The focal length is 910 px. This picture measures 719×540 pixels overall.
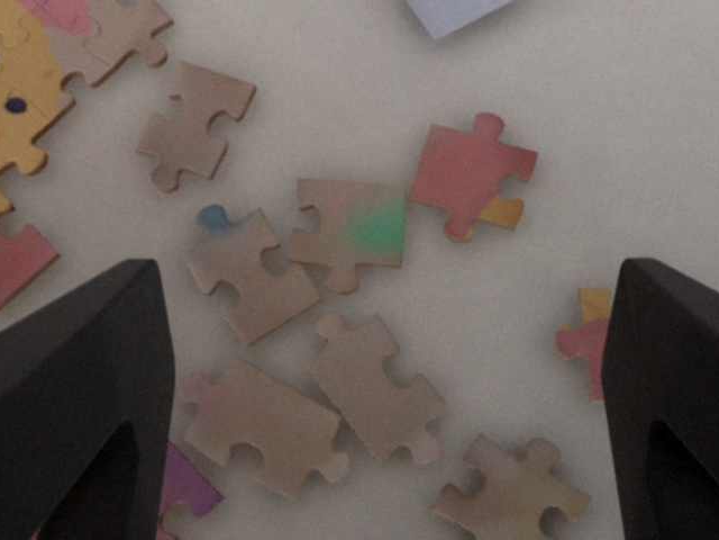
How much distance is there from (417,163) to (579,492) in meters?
0.07

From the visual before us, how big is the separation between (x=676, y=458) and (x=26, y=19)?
5.84 inches

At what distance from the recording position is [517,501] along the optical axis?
0.483 feet

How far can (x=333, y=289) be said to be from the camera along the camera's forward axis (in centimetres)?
15.8

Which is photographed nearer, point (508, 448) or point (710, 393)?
point (710, 393)

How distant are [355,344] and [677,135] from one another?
0.07m

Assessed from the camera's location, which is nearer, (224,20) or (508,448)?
(508,448)

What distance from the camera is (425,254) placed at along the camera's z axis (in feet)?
0.53

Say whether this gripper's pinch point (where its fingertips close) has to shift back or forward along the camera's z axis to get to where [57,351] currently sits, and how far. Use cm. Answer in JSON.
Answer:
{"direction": "back", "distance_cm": 2.8}

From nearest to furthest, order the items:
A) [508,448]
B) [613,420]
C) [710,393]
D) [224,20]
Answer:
[710,393], [613,420], [508,448], [224,20]

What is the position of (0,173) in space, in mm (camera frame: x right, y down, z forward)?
(-65, -17, 166)

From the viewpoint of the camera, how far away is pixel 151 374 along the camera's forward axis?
0.258 feet

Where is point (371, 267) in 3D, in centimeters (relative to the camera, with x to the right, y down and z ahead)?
(0.2, -0.1, 16.2)

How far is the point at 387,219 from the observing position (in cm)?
16.2

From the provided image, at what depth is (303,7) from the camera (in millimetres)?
178

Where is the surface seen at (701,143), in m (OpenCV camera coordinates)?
(0.064, -0.024, 0.169)

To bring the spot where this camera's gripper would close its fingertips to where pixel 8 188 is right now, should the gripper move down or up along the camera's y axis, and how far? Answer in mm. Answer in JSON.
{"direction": "up", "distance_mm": 19}

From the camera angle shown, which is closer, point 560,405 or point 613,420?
point 613,420

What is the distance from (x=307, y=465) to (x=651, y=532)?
0.08 m

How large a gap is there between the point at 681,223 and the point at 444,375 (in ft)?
0.17

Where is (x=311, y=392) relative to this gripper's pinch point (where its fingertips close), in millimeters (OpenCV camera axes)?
(-11, 17, 71)

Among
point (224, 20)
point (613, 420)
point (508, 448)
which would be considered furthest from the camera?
point (224, 20)

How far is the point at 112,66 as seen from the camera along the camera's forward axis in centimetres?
17.1

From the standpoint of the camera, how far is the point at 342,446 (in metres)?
0.15

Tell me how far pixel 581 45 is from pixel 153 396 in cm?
12.6

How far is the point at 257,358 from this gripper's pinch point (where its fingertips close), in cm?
7.6

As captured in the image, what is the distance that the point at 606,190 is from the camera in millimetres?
166
